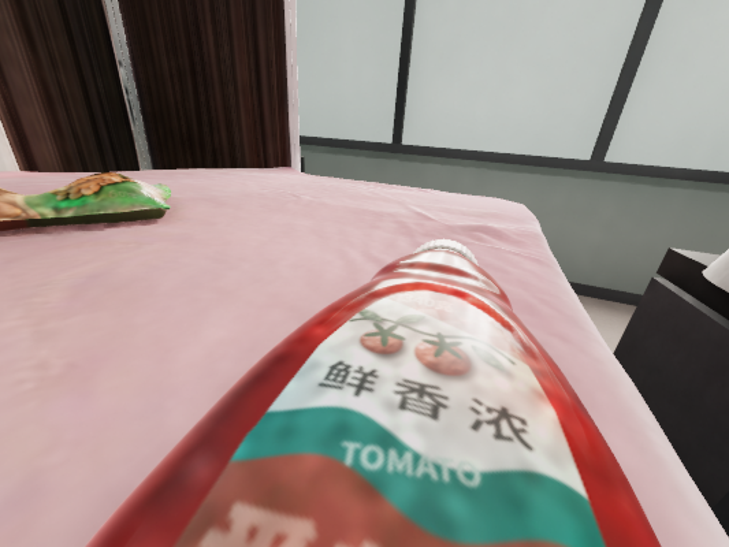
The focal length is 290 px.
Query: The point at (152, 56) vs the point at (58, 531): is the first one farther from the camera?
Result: Yes.
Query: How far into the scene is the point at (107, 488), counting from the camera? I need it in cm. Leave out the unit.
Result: 7.2
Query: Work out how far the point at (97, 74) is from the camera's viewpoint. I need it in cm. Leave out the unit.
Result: 67.3
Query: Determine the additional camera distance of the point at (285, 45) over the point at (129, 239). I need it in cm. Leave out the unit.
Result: 62.2
